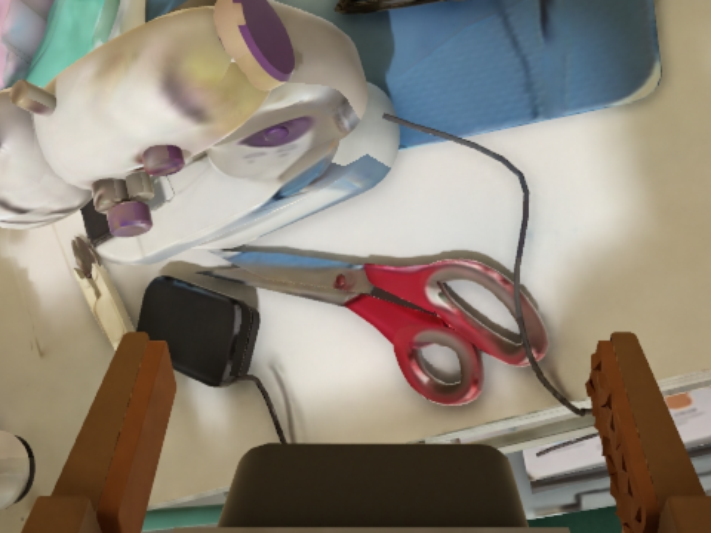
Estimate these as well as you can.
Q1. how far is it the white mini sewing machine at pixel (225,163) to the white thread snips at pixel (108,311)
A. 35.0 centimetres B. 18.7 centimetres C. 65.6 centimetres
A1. B.

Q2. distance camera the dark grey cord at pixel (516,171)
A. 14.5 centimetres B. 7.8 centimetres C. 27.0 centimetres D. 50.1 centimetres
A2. D.

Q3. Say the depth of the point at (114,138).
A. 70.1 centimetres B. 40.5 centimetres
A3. B.

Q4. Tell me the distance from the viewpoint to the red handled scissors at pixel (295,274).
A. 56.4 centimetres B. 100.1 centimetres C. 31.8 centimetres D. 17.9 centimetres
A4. A.

